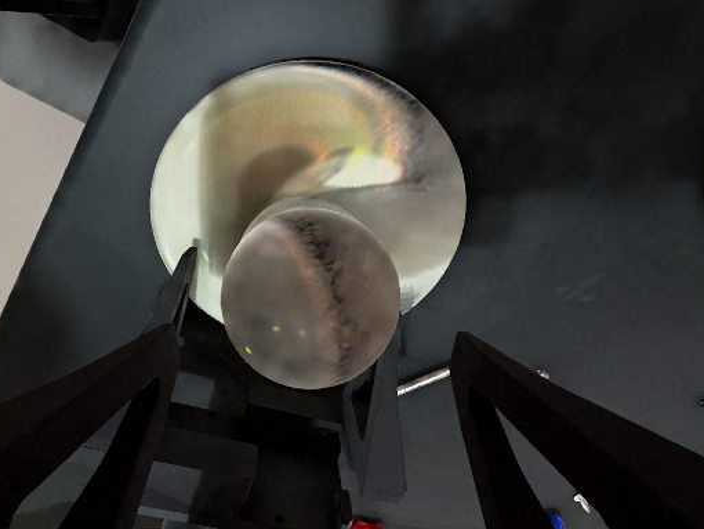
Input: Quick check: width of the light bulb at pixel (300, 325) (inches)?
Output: 2 inches.
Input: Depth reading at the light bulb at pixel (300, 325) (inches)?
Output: 4 inches.
